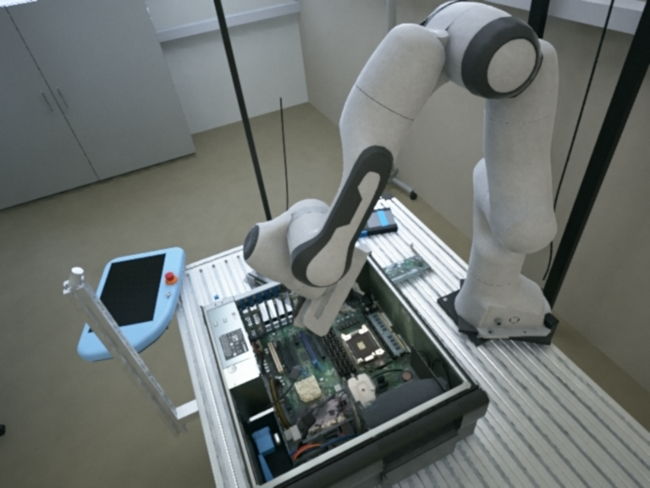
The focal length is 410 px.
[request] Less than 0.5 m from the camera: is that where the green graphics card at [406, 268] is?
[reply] no
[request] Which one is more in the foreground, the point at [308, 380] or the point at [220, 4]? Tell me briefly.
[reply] Looks like the point at [308, 380].
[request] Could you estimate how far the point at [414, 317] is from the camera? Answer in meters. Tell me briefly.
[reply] Approximately 0.86 m.
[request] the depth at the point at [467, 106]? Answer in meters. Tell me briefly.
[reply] Somewhere near 2.08 m.
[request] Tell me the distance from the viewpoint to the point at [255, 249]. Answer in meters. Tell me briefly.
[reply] About 0.73 m from the camera.
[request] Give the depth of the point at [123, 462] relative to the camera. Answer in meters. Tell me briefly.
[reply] That's 1.68 m.
